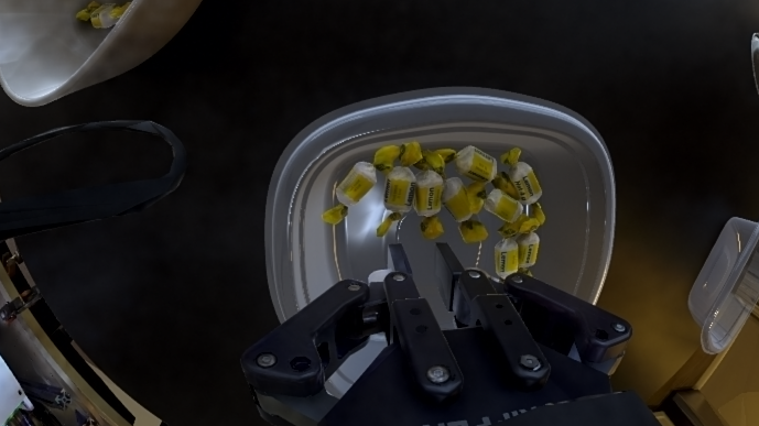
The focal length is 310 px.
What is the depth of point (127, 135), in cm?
15.2
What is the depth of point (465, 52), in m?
0.149
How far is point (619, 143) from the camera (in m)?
0.168
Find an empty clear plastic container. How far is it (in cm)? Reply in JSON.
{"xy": [725, 275], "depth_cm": 17.5}
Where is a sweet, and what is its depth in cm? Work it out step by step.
Pixel: (430, 226)
Edges: (427, 160), (428, 238)
Apparent size = sqrt((428 - 427)^2 + (238 - 160)^2) = 78 px
Physical size ≈ 4.3 cm
Depth = focal length * physical size / apparent size = 310 * 4.3 / 78 = 17.1 cm
